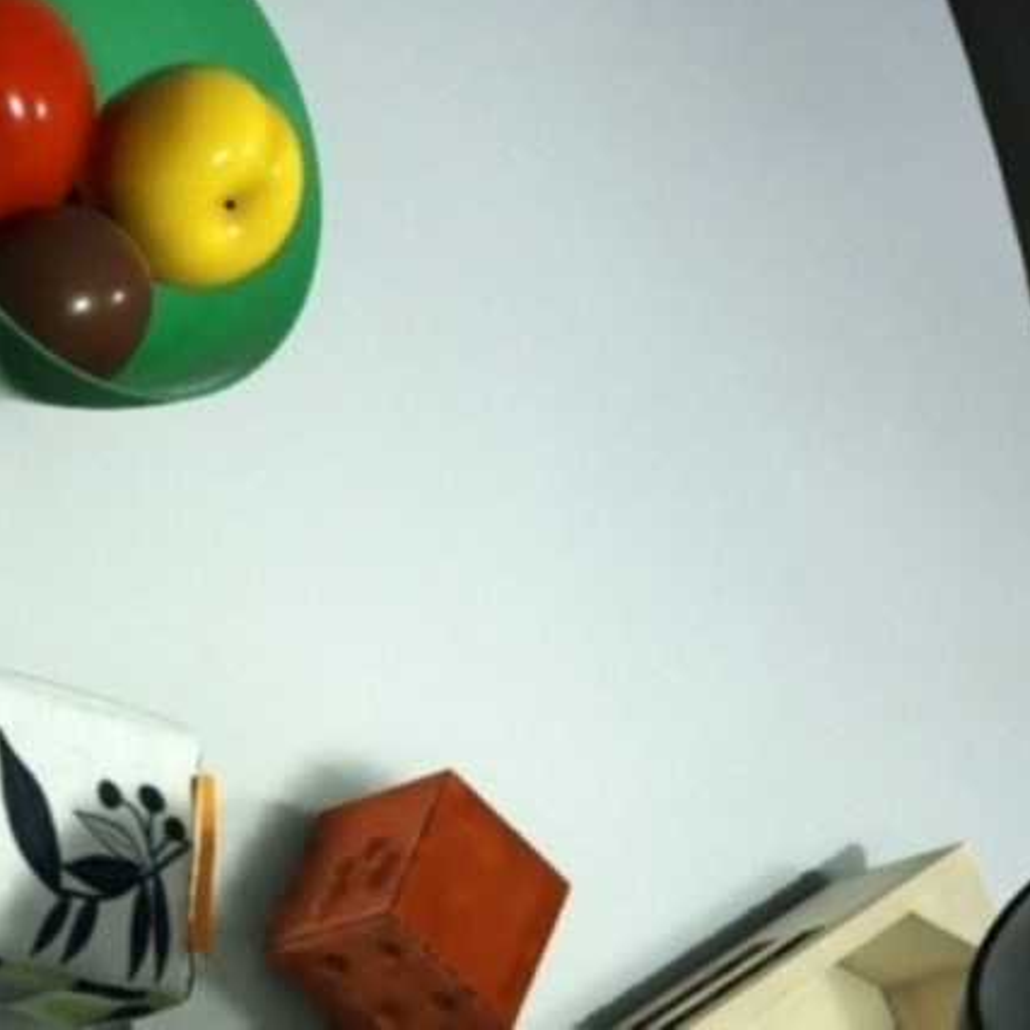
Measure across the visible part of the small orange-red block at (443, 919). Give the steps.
Physical size ~ 7.6 cm
Opposite edges: (302, 856), (540, 963)
Size in pixels = sqrt((540 - 302)**2 + (963 - 856)**2) = 261 px
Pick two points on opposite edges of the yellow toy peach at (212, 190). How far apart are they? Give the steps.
Physical size ~ 6.2 cm
Opposite edges: (118, 90), (273, 255)
Size in pixels = sqrt((273 - 118)**2 + (255 - 90)**2) = 226 px
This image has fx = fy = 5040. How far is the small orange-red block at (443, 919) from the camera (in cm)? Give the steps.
Distance from the camera = focal length * physical size / size in pixels = 5040 * 7.6 / 261 = 146.8 cm
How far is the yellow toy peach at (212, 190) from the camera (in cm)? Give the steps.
Distance from the camera = focal length * physical size / size in pixels = 5040 * 6.2 / 226 = 138.3 cm
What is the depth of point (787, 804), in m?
1.596
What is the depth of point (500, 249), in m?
1.572
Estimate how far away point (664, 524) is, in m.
1.591
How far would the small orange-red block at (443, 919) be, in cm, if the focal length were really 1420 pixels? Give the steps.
Distance from the camera = focal length * physical size / size in pixels = 1420 * 7.6 / 261 = 41.3 cm
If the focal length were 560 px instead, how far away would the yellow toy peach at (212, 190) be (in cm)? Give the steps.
Distance from the camera = focal length * physical size / size in pixels = 560 * 6.2 / 226 = 15.4 cm
